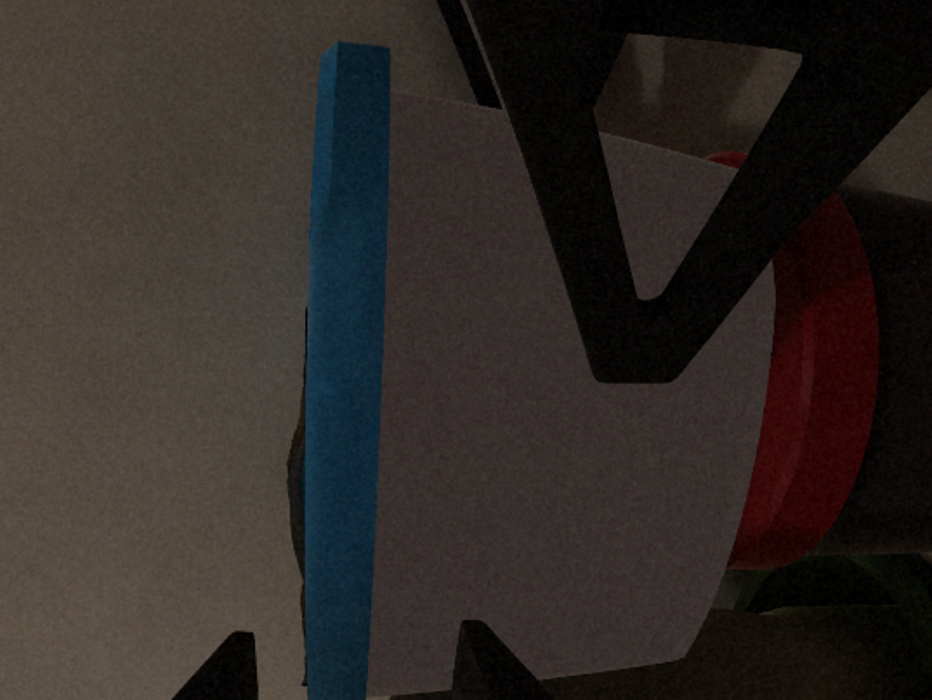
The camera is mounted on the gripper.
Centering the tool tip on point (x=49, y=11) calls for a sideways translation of 8.7 cm left.
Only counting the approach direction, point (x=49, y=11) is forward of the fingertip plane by 14.7 cm.
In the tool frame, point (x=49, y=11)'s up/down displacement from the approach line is 9.3 cm up.
